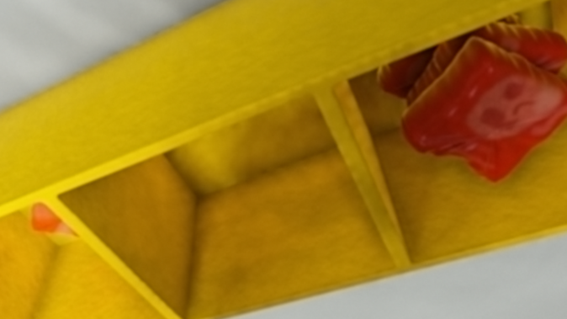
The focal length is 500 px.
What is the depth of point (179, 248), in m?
0.12
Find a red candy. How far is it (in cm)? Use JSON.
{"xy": [496, 115], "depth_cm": 8.1}
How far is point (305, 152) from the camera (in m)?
0.13
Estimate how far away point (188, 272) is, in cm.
11.9
